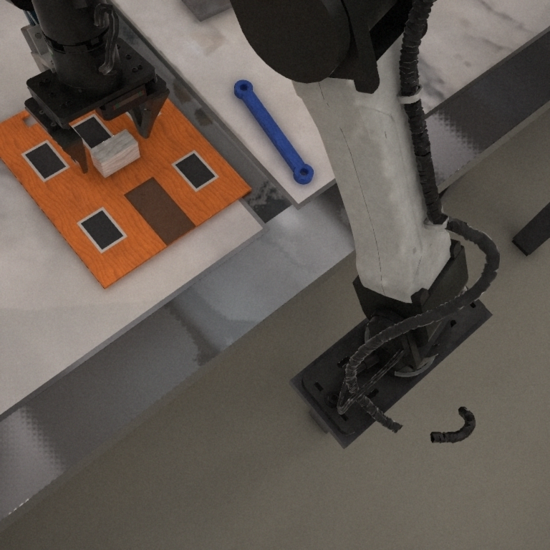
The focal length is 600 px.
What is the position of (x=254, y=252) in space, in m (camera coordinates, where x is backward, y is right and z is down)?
(-0.636, -0.021, -0.024)

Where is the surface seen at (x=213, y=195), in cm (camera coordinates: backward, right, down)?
(-65.2, -6.7, -8.5)

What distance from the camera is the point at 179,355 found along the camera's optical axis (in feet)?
1.915

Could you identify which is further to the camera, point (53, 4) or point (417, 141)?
point (53, 4)

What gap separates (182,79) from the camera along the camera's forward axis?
0.717m

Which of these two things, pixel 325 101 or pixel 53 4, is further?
pixel 53 4

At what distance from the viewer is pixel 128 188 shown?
0.645 metres

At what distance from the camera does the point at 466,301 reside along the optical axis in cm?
41.0

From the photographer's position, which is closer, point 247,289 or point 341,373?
point 341,373

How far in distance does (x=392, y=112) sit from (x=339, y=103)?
0.109 ft

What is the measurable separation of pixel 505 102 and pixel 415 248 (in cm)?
43.3

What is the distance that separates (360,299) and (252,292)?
0.155 m

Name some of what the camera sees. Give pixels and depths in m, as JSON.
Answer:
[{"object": "blue brace", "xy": [288, 154], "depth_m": 0.677}]

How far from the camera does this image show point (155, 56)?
0.726m

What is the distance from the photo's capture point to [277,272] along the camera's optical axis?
2.065 feet

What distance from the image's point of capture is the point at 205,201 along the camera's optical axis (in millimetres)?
648

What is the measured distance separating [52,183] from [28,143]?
0.058 m

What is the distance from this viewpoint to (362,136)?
0.350m
